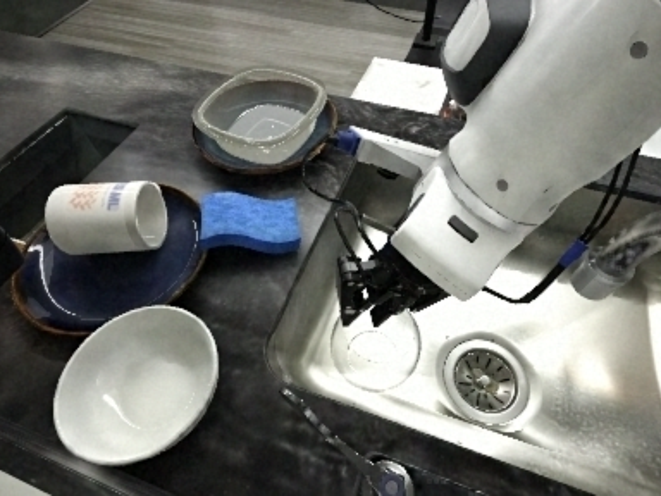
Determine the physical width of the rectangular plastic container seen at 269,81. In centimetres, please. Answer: 16.8 cm or so.
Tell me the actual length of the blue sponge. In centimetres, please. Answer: It's about 11.4 cm long.
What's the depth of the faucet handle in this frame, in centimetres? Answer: 27.7 cm from the camera.
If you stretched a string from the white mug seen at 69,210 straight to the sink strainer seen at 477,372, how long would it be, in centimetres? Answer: Best guess: 55.8 cm.
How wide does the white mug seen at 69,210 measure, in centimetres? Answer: I'd say 7.7 cm.
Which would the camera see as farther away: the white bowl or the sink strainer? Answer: The sink strainer, I'd say.
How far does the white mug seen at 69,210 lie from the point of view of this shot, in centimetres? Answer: Close to 40.3 cm.
